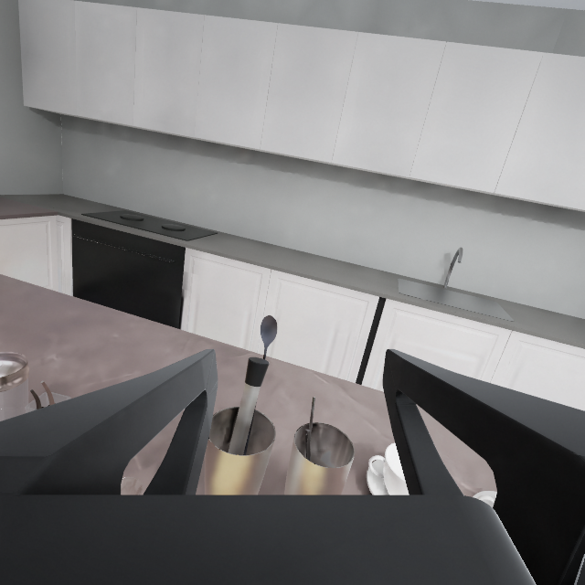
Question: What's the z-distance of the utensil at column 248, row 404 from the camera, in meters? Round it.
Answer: 0.49 m

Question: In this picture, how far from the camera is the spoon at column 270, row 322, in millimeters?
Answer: 520 mm

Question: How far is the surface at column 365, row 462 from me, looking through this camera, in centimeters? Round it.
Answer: 69 cm

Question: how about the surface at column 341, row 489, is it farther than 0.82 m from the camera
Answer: no

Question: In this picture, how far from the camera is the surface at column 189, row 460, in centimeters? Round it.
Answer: 9 cm

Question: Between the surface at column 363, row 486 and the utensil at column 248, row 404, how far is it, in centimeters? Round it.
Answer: 31 cm

